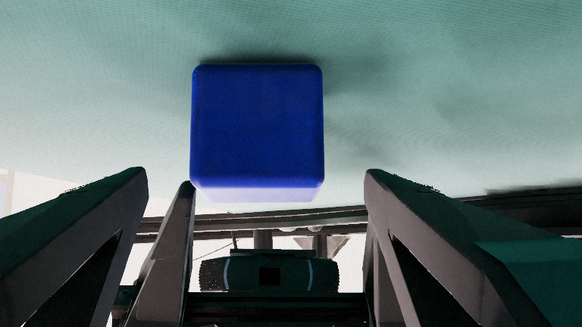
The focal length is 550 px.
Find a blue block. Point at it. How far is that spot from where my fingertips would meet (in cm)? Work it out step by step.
Where the fingertips would meet: pixel (257, 173), depth ≈ 16.3 cm
Blue block: pixel (283, 138), depth ≈ 16.5 cm
Ahead = object depth − fingertip depth = 16.5 − 16.3 = 0.2 cm
Right of the fingertips ≈ 0.8 cm
Down from the fingertips ≈ -1.0 cm
Total distance = √(ahead² + right² + down²) = √(0.2² + 0.8² + (-1.0)²) = 1.3 cm
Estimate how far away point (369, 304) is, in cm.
25.5
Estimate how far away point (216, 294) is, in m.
0.260
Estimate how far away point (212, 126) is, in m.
0.165
